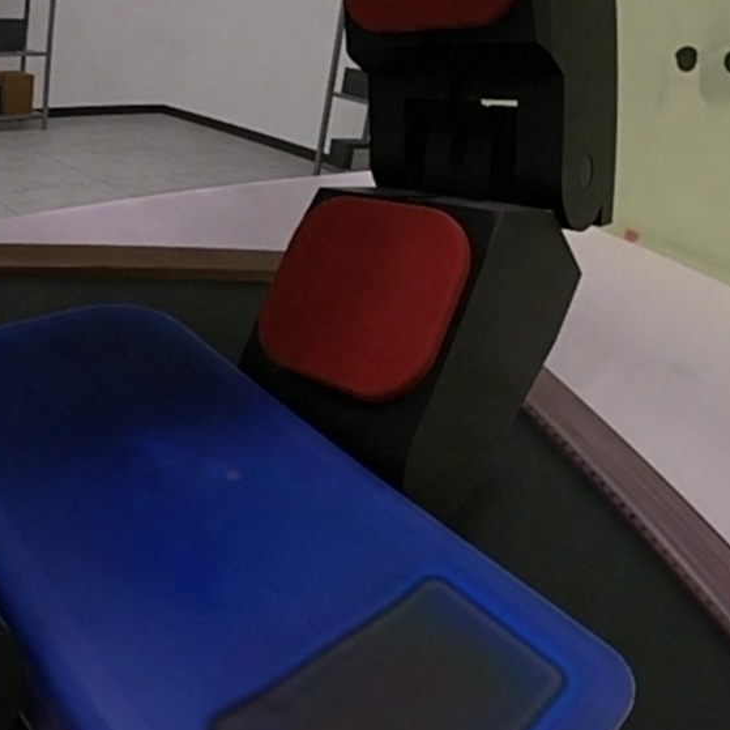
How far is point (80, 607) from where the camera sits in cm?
6.1

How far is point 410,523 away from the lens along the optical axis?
8.3 cm

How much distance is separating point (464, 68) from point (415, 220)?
0.102 ft

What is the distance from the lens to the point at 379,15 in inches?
4.04

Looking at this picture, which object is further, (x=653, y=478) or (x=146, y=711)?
(x=653, y=478)

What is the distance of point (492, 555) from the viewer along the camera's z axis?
151 millimetres

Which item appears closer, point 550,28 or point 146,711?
point 146,711

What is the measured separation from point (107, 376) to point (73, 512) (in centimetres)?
3.0

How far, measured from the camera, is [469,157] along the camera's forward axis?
0.112 m

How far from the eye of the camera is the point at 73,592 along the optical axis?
6.2cm

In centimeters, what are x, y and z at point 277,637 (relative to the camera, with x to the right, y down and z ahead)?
(-0.8, 2.8, 6.4)

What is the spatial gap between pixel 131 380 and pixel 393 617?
54 millimetres

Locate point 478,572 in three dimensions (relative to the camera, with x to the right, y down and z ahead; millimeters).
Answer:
(14, 25, 78)

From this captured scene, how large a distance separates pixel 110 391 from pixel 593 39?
0.098m

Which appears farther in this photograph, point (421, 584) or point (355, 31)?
point (355, 31)

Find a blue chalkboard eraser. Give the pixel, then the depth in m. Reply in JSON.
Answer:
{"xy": [132, 481], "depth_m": 0.079}

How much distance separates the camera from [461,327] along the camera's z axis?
0.301ft

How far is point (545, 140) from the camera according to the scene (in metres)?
0.102
